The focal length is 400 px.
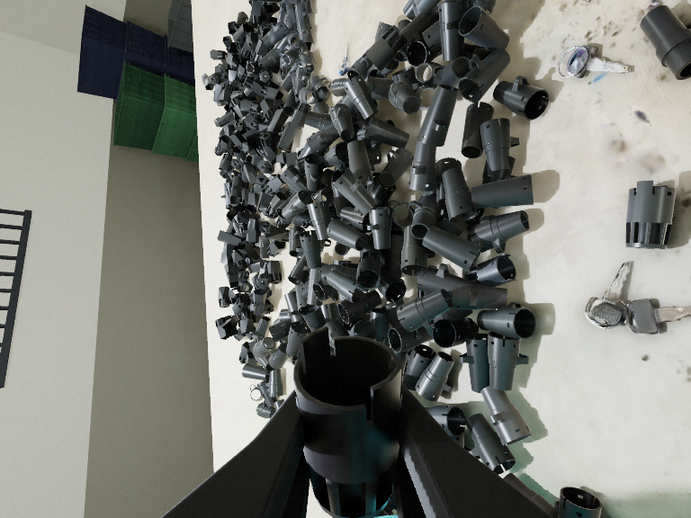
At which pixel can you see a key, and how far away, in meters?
(585, 56), 0.312 meters

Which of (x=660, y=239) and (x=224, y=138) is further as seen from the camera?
(x=224, y=138)

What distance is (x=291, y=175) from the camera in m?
0.549

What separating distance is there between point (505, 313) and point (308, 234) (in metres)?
0.265

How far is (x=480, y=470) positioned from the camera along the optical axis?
0.065m

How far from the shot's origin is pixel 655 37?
0.871ft

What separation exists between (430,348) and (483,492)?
1.225 ft

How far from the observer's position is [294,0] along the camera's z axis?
0.682 metres

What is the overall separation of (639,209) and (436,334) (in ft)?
0.593

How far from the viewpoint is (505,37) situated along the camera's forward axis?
364mm

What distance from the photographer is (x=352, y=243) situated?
0.446 m

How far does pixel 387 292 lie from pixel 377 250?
48mm

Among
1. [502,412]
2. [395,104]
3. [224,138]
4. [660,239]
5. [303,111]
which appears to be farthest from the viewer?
[224,138]

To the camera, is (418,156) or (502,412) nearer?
(502,412)

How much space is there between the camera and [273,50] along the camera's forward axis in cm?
77.3

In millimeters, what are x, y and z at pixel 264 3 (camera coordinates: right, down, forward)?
(-178, -567, 893)

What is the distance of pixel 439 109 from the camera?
34.6 cm

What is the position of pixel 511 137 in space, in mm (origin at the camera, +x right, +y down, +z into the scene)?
(146, -107, 354)

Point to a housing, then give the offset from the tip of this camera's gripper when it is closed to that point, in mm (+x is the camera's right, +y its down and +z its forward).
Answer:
[344,444], offset (-2, 0, -28)

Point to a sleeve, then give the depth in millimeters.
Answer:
(504, 317), 325 millimeters
